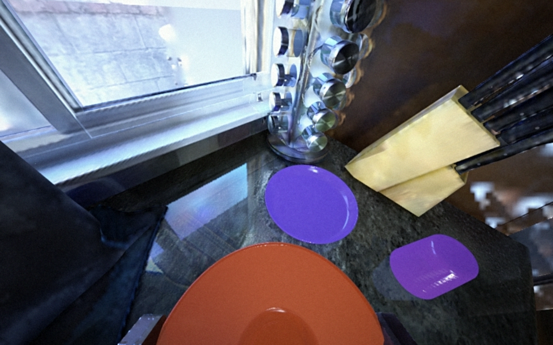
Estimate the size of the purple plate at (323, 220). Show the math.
Physical size ~ 18.6 cm
Edge pixels: (267, 182), (354, 226)
Size in the image = sqrt((354 - 267)**2 + (226 - 182)**2) = 97 px
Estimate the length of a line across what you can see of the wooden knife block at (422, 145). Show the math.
Physical size ~ 14.8 cm
Edge pixels: (405, 121), (454, 191)
Size in the image = sqrt((454 - 405)**2 + (191 - 121)**2) = 85 px
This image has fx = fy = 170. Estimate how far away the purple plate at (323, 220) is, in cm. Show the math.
Distance = focal length * physical size / size in the image = 170 * 18.6 / 97 = 32.6 cm
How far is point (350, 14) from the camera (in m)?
0.24
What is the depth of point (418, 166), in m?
0.32
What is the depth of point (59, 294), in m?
0.20
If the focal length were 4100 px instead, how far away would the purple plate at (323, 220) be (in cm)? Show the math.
Distance = focal length * physical size / size in the image = 4100 * 18.6 / 97 = 786.2 cm
